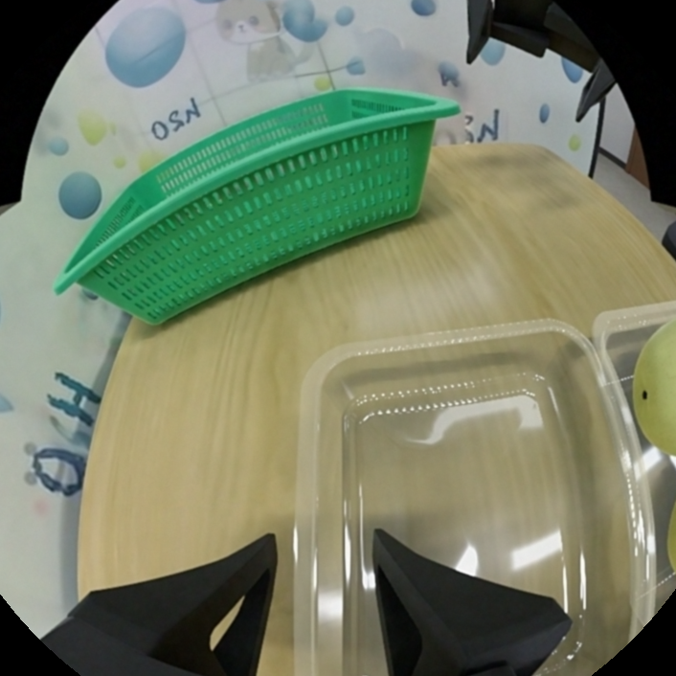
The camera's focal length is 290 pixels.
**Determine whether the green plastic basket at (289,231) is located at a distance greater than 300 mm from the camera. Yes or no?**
No

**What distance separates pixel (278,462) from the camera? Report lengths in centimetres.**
Approximately 14.6 cm

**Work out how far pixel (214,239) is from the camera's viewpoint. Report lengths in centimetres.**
Approximately 18.6 cm

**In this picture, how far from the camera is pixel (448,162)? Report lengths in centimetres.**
Approximately 30.6 cm

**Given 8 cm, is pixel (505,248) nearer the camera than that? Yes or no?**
No

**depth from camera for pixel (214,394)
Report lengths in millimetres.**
Approximately 183 mm

